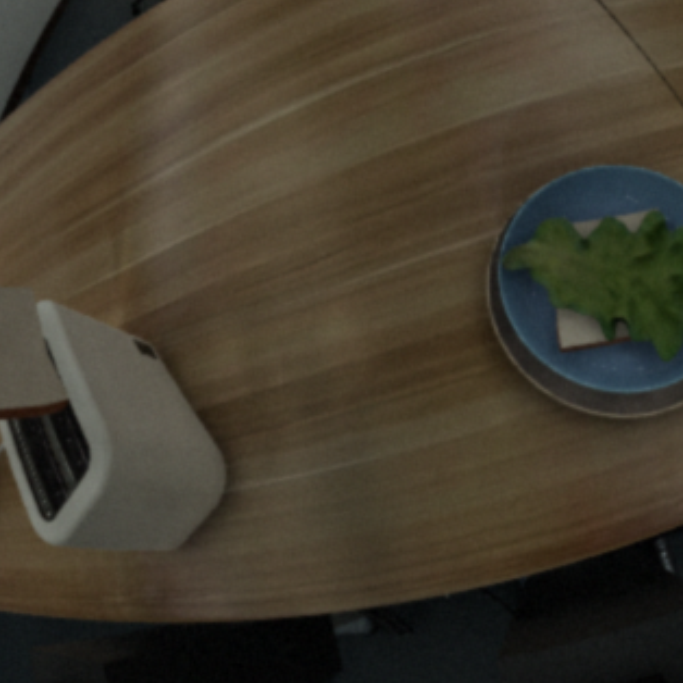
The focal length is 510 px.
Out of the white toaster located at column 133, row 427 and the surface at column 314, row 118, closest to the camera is the white toaster located at column 133, row 427.
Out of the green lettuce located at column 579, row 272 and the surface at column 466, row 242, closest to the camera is the green lettuce located at column 579, row 272.
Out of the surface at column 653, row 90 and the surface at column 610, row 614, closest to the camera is the surface at column 610, row 614.
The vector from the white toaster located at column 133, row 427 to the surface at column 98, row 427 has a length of 3 centimetres.
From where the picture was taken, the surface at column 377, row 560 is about 38 centimetres away.
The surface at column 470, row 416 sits 39 centimetres from the camera.
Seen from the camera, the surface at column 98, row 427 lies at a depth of 34 centimetres.
